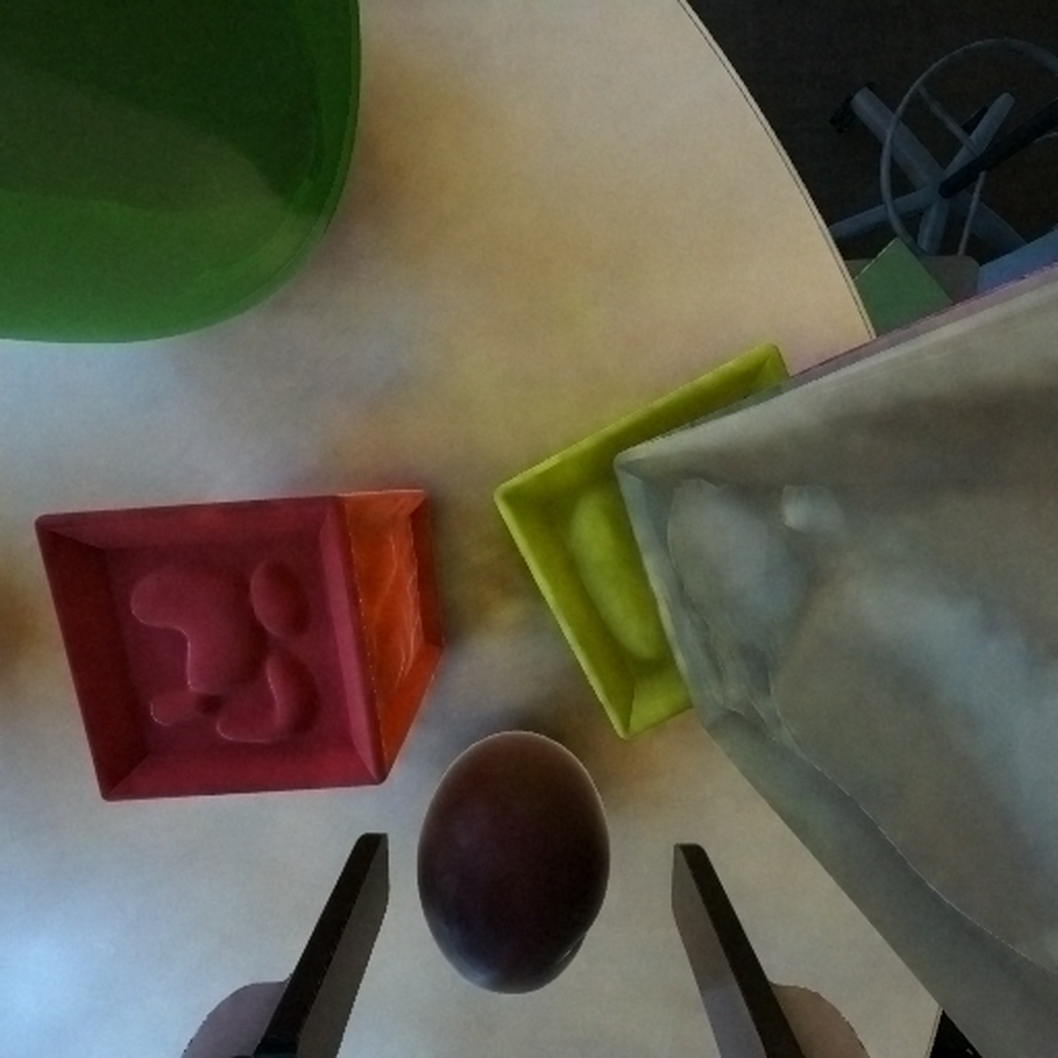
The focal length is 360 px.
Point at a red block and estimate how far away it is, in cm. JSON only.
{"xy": [310, 627], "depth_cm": 6.9}
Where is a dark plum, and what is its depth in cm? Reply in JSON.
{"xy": [517, 858], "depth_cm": 8.0}
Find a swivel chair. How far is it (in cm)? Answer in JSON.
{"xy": [932, 184], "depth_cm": 93.8}
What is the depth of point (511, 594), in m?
0.12
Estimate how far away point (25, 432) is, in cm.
11.3
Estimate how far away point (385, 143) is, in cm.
10.5
